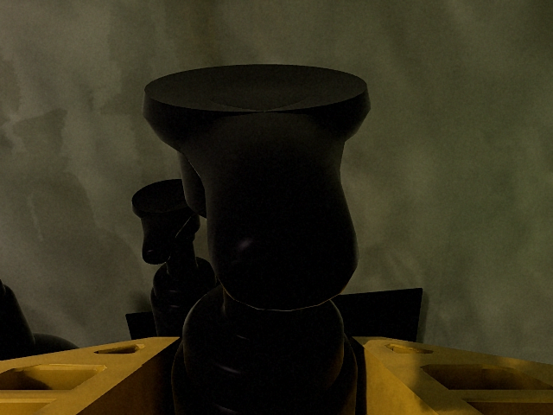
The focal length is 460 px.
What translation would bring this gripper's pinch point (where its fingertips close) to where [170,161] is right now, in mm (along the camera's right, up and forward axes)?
(-45, 48, 122)

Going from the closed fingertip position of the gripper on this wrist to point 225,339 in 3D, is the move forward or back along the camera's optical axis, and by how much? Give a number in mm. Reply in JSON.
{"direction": "back", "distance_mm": 19}

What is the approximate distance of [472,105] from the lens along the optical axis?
201 millimetres

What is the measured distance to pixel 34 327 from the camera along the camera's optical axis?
0.776ft

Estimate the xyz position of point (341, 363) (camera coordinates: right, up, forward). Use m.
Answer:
(0.009, -0.022, 0.064)

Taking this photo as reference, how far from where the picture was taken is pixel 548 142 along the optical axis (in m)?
0.213

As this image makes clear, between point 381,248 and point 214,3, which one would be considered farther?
point 381,248

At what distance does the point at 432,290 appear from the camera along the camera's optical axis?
248 millimetres

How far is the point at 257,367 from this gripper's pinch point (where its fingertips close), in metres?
0.024

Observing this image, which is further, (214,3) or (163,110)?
(214,3)

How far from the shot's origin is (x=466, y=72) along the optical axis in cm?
19.4

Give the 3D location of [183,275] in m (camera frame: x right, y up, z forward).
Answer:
(-0.033, -0.024, 0.164)

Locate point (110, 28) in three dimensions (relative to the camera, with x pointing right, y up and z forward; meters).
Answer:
(-0.063, 0.068, 0.174)

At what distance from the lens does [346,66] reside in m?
0.189

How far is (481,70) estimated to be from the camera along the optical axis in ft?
0.638

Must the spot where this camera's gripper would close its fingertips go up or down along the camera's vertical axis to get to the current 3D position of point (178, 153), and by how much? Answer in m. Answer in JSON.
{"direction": "up", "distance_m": 0.034}

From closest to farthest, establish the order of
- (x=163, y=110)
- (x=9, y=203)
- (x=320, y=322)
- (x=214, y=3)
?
(x=163, y=110)
(x=320, y=322)
(x=214, y=3)
(x=9, y=203)

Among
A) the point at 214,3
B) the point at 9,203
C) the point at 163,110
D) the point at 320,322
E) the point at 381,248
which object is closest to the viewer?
the point at 163,110

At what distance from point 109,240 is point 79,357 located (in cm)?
16.5

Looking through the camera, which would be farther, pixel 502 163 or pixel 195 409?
pixel 502 163

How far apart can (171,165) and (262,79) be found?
153mm

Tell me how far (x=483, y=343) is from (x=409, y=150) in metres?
0.138

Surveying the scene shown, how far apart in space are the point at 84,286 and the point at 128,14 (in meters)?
0.131

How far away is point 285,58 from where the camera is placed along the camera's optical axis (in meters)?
0.185

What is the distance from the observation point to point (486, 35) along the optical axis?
188mm

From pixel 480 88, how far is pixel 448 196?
2.06 inches
